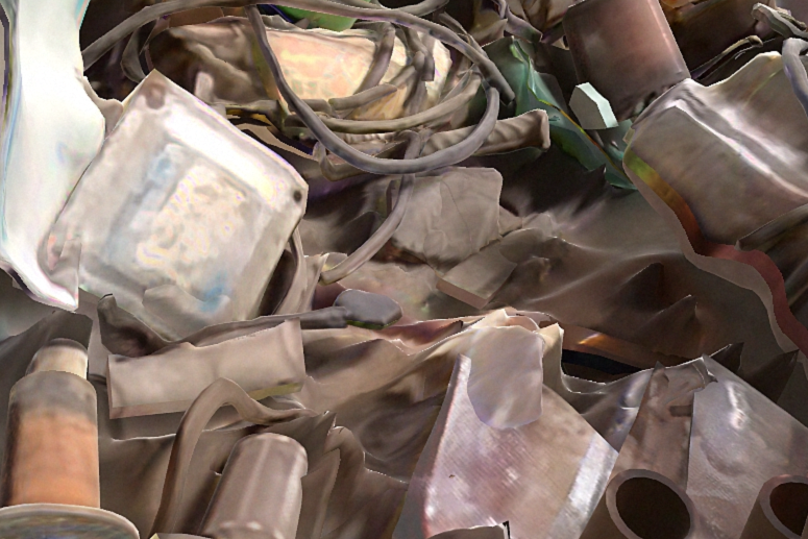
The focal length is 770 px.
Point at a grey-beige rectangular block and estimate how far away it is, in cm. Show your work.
Location: (279, 368)
Edges: (107, 392), (303, 353)
Span in pixels = √((303 - 107)² + (392 - 353)²) = 200 px
Actual span ≈ 9.2 cm
Distance from the camera = focal length · actual span / span in pixels = 770 · 9.2 / 200 = 35.4 cm
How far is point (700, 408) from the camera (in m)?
0.327
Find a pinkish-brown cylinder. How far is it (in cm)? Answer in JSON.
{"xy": [636, 65], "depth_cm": 55.9}
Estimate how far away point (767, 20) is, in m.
0.442
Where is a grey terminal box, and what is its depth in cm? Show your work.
Location: (193, 197)
Edges: (86, 167), (273, 274)
Span in pixels = √((273 - 86)² + (274 - 167)²) = 215 px
Actual span ≈ 11.0 cm
Distance from the camera = focal length · actual span / span in pixels = 770 · 11.0 / 215 = 39.4 cm
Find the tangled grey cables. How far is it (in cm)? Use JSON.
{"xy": [402, 131], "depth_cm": 54.7}
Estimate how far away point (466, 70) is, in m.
0.579
